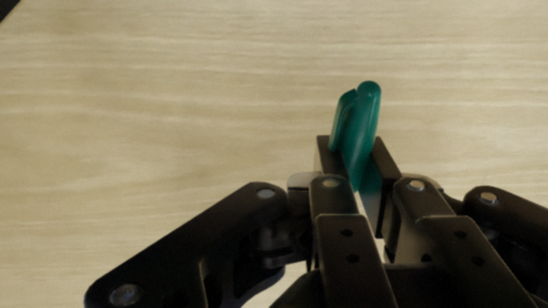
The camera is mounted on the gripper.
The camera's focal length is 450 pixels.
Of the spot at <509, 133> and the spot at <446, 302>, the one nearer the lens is the spot at <446, 302>.
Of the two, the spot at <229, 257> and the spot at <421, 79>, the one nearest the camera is the spot at <229, 257>.
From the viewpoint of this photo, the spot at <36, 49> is 243 millimetres away.
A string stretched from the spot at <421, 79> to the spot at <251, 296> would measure 175 millimetres.
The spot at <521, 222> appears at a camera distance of 112 millimetres.
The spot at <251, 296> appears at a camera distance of 121 millimetres.
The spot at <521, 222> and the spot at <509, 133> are 173 millimetres apart.
